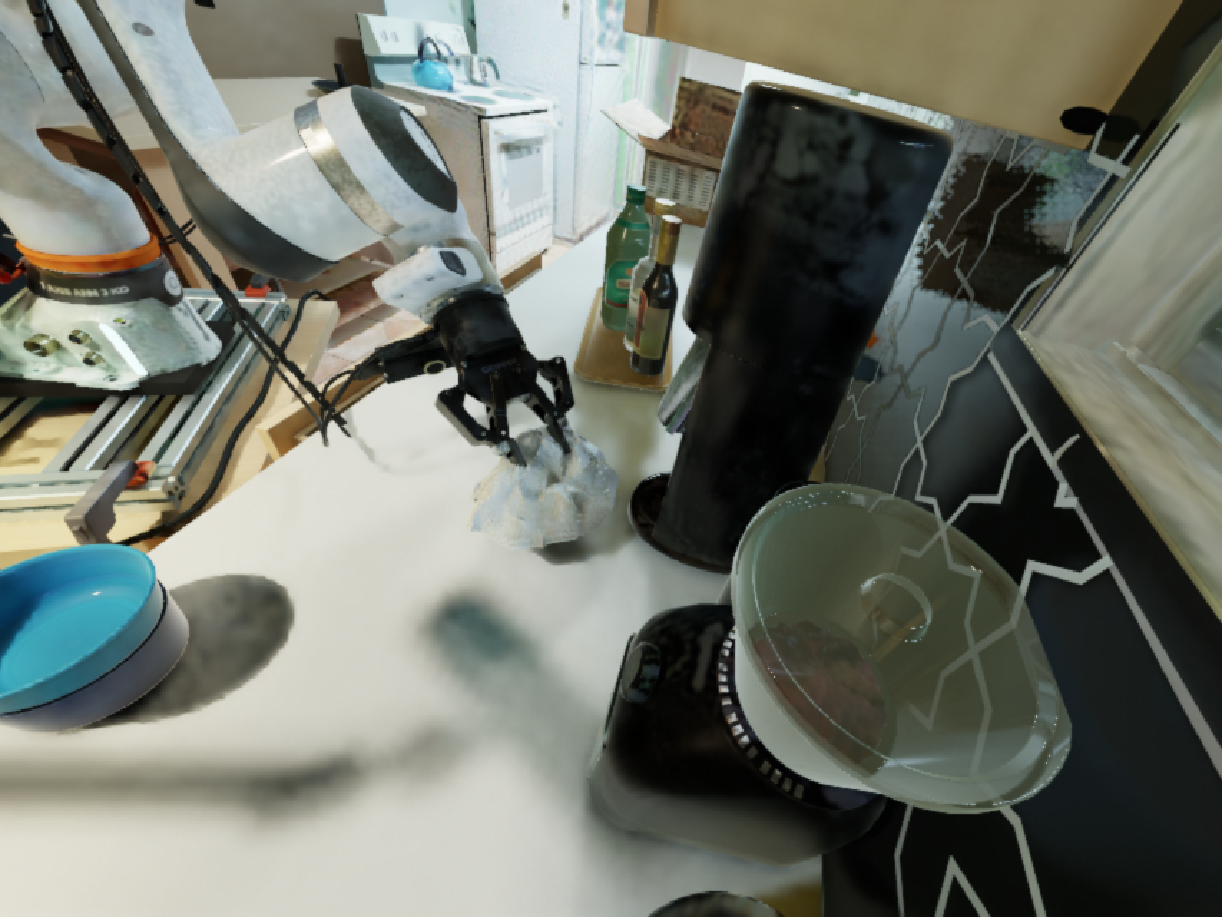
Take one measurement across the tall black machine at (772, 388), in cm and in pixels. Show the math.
Real size ≈ 41.1 cm
Endpoints: (722, 574), (852, 101)
Apparent size = √((852 - 722)² + (574 - 101)²) = 491 px
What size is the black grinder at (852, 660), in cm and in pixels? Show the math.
Real size ≈ 26.0 cm
Endpoints: (599, 730), (1029, 612)
Apparent size = √((1029 - 599)² + (730 - 612)²) = 446 px
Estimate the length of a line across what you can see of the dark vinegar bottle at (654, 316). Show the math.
Real size ≈ 21.9 cm
Endpoints: (643, 375), (671, 235)
Apparent size = √((671 - 643)² + (375 - 235)²) = 143 px
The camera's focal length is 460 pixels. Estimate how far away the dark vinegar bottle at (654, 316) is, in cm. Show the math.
Distance = focal length · real size / apparent size = 460 · 21.9 / 143 = 70.4 cm
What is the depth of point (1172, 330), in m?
0.275
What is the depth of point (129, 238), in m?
0.576
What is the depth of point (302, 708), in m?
0.363
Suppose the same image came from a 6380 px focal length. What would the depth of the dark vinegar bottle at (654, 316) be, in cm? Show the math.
Distance = focal length · real size / apparent size = 6380 · 21.9 / 143 = 977.1 cm
